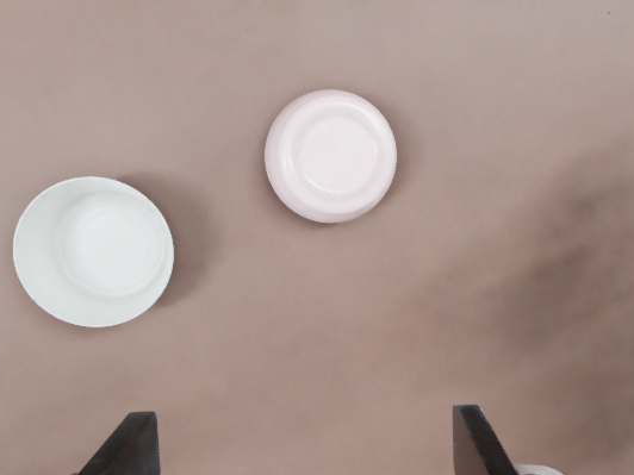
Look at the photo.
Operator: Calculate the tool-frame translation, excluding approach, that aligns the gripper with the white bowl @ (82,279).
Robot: Go 21.6 cm to the left and 2.2 cm down.
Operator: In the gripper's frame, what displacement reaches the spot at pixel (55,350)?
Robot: In gripper coordinates, the offset from the fingertips to the spot at pixel (55,350) is 24.4 cm to the left, 8.6 cm down and 28.9 cm forward.
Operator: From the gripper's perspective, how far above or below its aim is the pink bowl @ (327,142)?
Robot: A correction of 9.5 cm up.
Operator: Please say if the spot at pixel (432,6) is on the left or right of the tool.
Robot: From what I can see, right.
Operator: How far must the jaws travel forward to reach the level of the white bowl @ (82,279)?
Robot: Around 29.0 cm forward.
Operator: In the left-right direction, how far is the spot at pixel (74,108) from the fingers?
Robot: Probably 21.6 cm to the left.
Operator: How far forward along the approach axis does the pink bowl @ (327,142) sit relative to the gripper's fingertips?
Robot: Approximately 27.7 cm.
